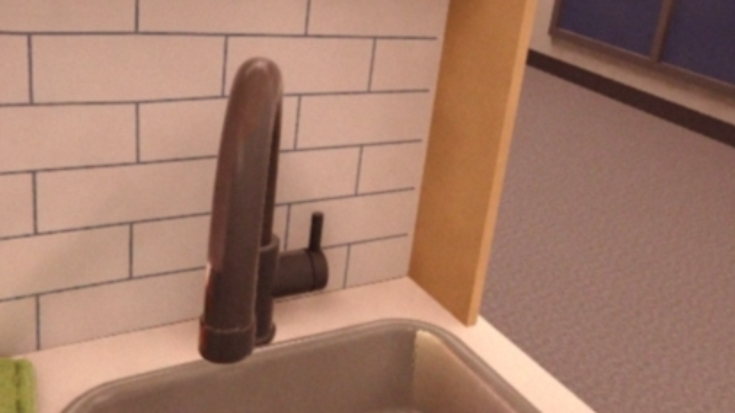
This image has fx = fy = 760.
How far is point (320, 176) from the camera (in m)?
0.504
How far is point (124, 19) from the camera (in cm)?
39.9
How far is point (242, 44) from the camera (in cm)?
44.2
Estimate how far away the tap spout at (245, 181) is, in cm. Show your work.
Actual size ~ 13.8 cm
Endpoints: (227, 363), (258, 57)
Apparent size = sqrt((258 - 227)**2 + (363 - 57)**2) = 308 px
Depth = focal length * actual size / apparent size = 760 * 13.8 / 308 = 34.1 cm
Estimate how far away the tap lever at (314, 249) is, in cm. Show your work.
Actual size ~ 5.0 cm
Endpoints: (312, 214), (318, 290)
Apparent size = sqrt((318 - 312)**2 + (290 - 214)**2) = 76 px
Depth = focal length * actual size / apparent size = 760 * 5.0 / 76 = 50.0 cm
